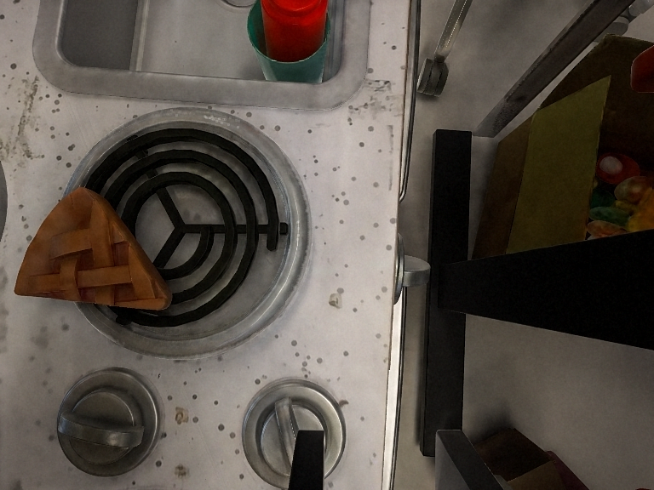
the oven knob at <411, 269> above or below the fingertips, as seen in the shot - above
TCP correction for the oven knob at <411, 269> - right 1.6 inches; up 1.1 inches
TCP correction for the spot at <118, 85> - left 5.1 inches; up 5.3 inches
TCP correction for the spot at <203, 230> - left 3.0 inches; up 2.2 inches
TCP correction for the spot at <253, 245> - left 2.0 inches; up 1.9 inches
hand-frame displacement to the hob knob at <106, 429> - left 4.7 inches; down 1.5 inches; forward 3.3 inches
